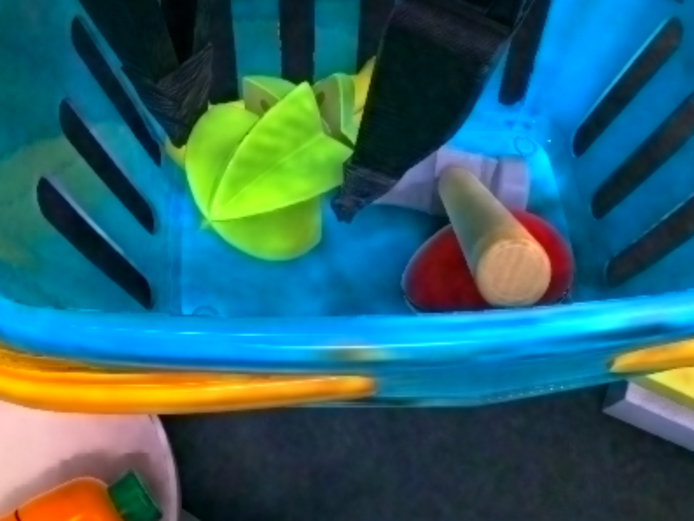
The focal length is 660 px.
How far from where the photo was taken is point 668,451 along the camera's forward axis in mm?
235

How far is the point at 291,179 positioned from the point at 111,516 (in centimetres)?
11.6

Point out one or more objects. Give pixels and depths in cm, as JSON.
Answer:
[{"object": "green vegetable", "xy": [275, 156], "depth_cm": 16.2}]

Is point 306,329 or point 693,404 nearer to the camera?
point 306,329

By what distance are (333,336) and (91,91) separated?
0.462 ft

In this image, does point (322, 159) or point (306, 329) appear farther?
point (322, 159)

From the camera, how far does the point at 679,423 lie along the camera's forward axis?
21.8 cm

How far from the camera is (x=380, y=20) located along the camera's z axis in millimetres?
319

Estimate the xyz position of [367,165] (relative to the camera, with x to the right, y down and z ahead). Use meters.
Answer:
(0.005, -0.021, 0.146)

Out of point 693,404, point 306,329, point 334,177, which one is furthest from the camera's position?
point 693,404

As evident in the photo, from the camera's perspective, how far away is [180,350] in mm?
106

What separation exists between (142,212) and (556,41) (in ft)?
0.621

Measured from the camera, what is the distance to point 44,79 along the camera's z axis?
0.170 metres

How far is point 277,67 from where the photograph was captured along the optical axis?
26.2 cm

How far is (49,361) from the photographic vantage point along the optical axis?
11.0cm

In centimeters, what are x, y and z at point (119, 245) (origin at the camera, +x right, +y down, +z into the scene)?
(-7.7, -0.5, 21.3)

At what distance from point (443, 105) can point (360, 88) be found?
0.142 m

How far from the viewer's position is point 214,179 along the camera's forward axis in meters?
0.159
